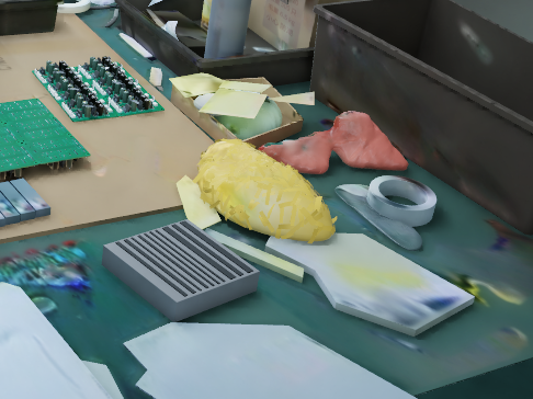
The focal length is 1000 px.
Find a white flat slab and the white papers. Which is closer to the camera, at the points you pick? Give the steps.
White flat slab: at (380, 272), depth ≈ 139.6 cm
White papers: at (312, 388), depth ≈ 118.5 cm
Comparison: 118.5 < 139.6
Answer: white papers
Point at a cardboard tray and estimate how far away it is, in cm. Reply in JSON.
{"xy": [218, 103], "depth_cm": 171.7}
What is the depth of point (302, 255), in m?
1.412
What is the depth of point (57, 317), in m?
1.258
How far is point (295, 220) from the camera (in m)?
1.436
